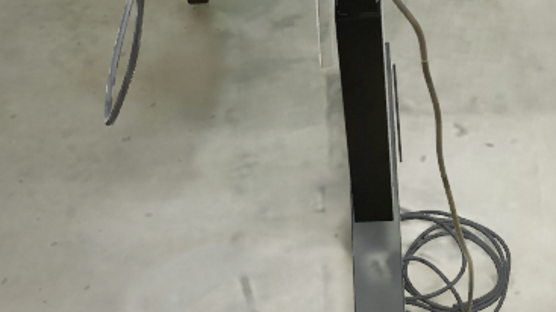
<question>How far apart are point column 549, row 118 and point column 190, row 211 in real space, point to point? [feet] Return JSON.</question>
<answer>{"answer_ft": 1.7}</answer>
<question>how far is point column 441, row 261 from point column 327, row 78 in real life
[feet] Return JSON.</question>
<answer>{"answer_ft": 1.2}</answer>
<question>Give me the range from the camera to point column 520, row 309. [feet] Return JSON.</question>
<answer>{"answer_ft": 5.9}</answer>
<question>Point column 549, row 118 is how far from the camera? [feet] Return JSON.</question>
<answer>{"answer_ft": 6.6}</answer>
